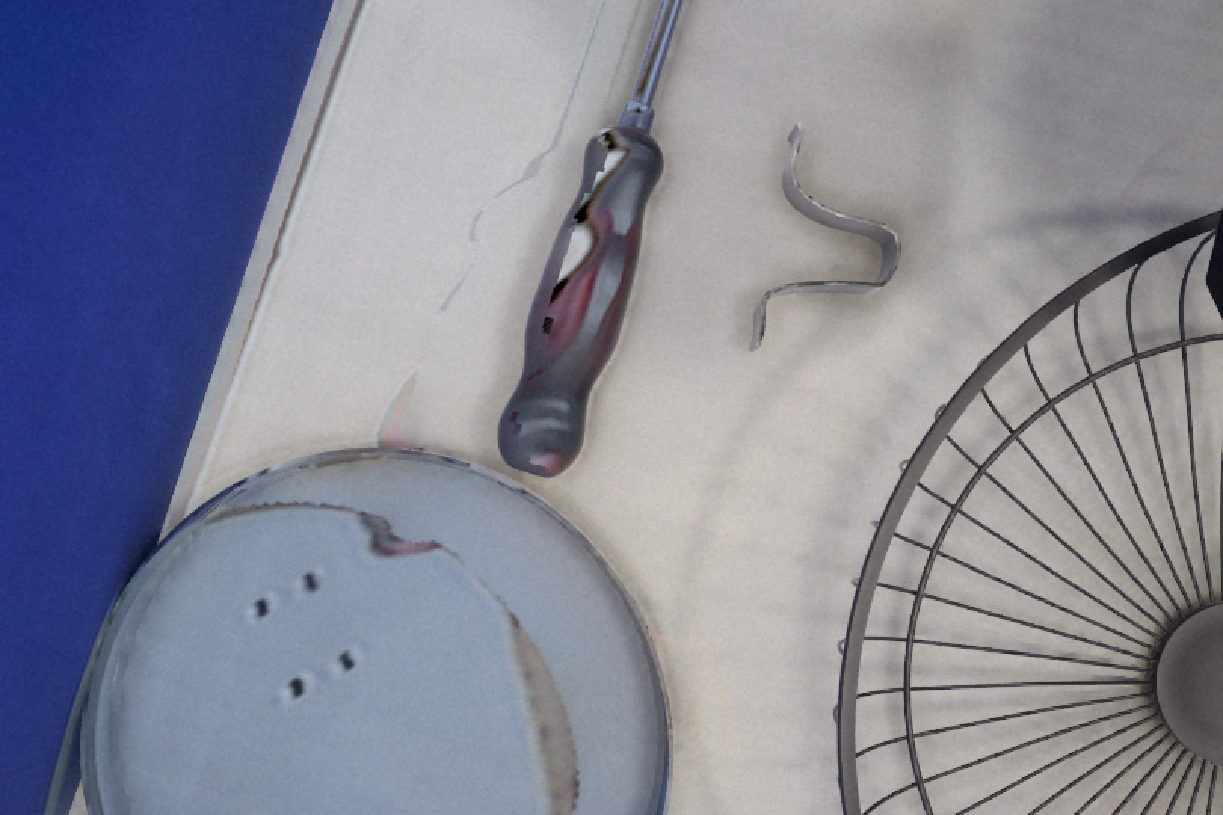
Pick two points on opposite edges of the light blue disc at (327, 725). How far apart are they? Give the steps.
Physical size ≈ 20.2 cm
Endpoints: (81, 725), (671, 725)
Apparent size = 671 - 81 = 590 px
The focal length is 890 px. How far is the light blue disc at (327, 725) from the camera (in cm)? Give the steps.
Distance from the camera = focal length · physical size / apparent size = 890 · 20.2 / 590 = 30.5 cm
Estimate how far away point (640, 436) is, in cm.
30.8
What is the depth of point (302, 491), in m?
0.311
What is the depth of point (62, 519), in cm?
25.2
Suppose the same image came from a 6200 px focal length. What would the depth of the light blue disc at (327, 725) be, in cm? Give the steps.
Distance from the camera = focal length · physical size / apparent size = 6200 · 20.2 / 590 = 212.3 cm
